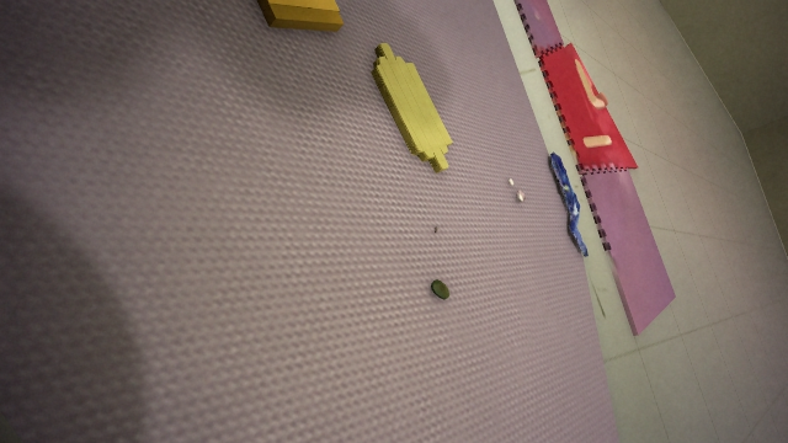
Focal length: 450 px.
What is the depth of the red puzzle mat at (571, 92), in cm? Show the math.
Physical size ≈ 30.8 cm
Endpoints: (552, 50), (608, 170)
Apparent size = √((608 - 552)² + (170 - 50)²) = 132 px
Distance = focal length × physical size / apparent size = 450 × 30.8 / 132 = 105.0 cm
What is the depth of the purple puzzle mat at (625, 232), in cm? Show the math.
Physical size ≈ 32.8 cm
Endpoints: (604, 170), (654, 317)
Apparent size = √((654 - 604)² + (317 - 170)²) = 155 px
Distance = focal length × physical size / apparent size = 450 × 32.8 / 155 = 95.2 cm
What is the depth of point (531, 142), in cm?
80.2
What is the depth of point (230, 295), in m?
0.34
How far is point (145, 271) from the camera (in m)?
0.31
